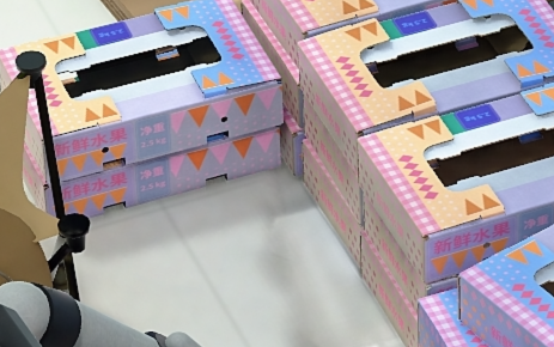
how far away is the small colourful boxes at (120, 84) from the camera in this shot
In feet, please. 17
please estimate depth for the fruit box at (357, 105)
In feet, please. 16
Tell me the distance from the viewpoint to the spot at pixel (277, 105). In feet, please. 17
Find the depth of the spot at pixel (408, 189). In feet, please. 15
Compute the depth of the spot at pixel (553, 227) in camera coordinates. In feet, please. 15
